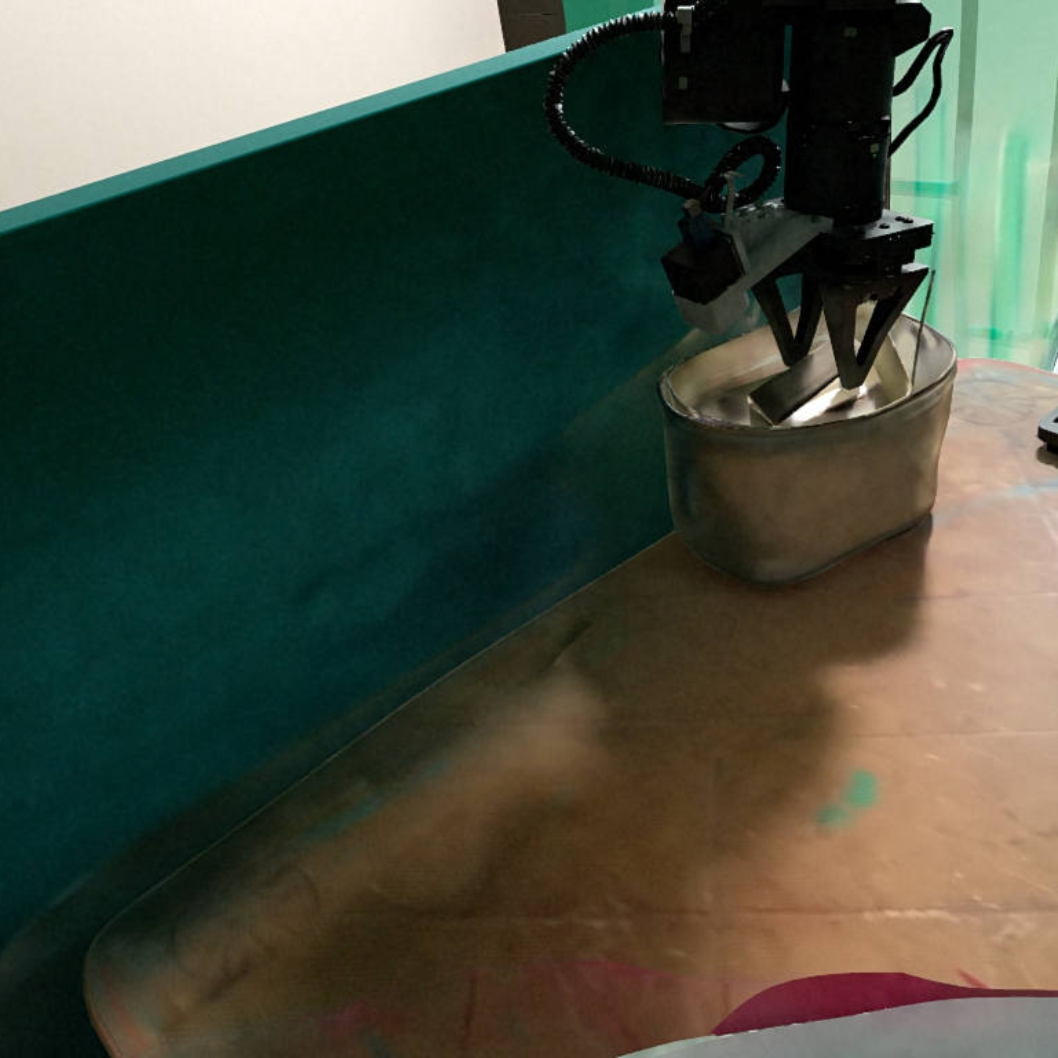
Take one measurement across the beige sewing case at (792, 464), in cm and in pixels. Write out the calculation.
True span ≈ 17.4 cm
Endpoints: (668, 486), (943, 438)
Apparent span = √((943 − 668)² + (486 − 438)²) = 279 px
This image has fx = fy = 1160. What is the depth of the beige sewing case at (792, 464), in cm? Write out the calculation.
Depth = focal length × true span ÷ apparent span = 1160 × 17.4 ÷ 279 = 72.3 cm
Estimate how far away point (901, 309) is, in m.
0.683
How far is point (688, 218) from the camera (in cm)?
61.3
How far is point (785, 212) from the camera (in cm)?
65.4
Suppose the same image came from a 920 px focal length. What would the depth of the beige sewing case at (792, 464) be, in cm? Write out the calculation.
Depth = focal length × true span ÷ apparent span = 920 × 17.4 ÷ 279 = 57.4 cm
